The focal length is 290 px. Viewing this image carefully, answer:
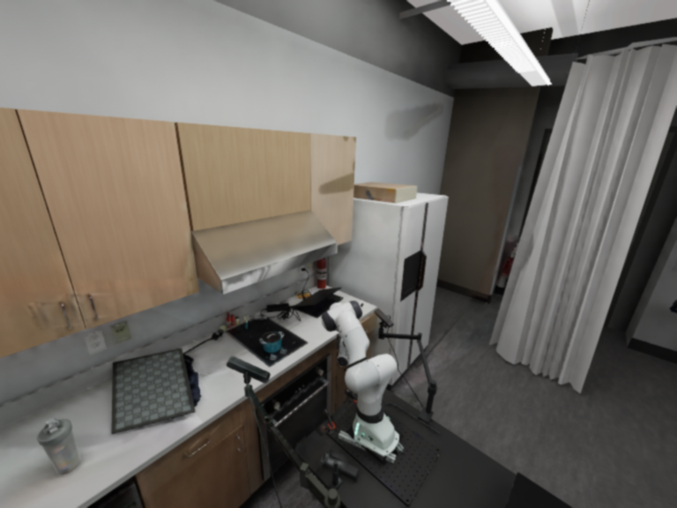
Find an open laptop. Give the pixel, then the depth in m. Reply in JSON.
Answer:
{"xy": [318, 298], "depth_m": 2.230}

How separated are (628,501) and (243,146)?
10.361 feet

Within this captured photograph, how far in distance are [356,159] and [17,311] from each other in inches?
92.14

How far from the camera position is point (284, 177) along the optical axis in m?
1.64

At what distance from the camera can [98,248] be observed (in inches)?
42.31

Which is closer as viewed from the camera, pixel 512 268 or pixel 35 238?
pixel 35 238

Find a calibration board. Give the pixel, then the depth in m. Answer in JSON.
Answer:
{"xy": [144, 389], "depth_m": 1.387}

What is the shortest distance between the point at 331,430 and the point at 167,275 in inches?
41.99

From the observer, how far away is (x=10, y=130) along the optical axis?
848mm

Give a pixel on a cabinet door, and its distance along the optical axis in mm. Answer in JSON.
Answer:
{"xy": [113, 277], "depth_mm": 1133}

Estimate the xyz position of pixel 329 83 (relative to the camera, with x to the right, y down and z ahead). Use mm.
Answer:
(-70, -1292, 2171)

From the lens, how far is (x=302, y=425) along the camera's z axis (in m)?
1.89

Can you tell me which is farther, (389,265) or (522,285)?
(522,285)

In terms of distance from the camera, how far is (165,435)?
1.23 meters

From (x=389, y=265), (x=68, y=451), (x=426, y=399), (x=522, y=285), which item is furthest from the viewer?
(x=522, y=285)

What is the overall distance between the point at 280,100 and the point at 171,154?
98.7 centimetres

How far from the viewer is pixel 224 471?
1487mm

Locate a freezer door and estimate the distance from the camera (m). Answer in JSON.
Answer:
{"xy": [405, 299], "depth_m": 2.297}

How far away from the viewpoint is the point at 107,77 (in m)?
1.24

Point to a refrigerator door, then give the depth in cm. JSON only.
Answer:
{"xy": [434, 251], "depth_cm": 256.3}

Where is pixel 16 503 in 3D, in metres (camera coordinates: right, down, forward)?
(-1.109, 0.857, 0.987)

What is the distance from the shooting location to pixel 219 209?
4.570ft
